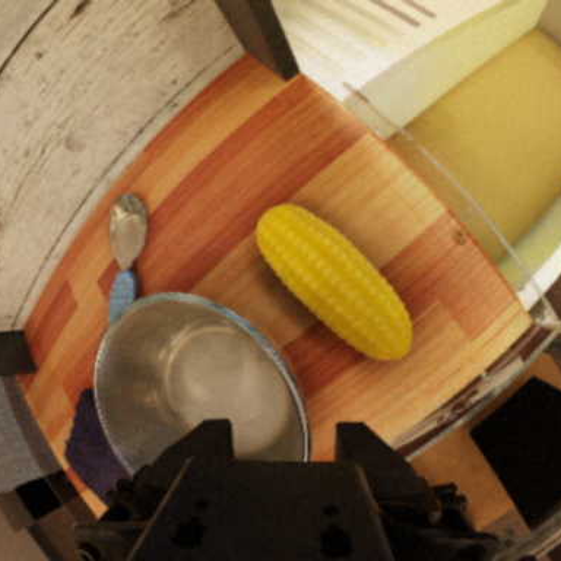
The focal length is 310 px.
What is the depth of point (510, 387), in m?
0.426
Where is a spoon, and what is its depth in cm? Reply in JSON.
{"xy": [123, 221], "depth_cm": 18.1}
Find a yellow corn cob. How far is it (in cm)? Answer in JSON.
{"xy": [297, 249], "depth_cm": 12.5}
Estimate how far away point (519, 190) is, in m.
0.217
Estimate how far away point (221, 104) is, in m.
0.172
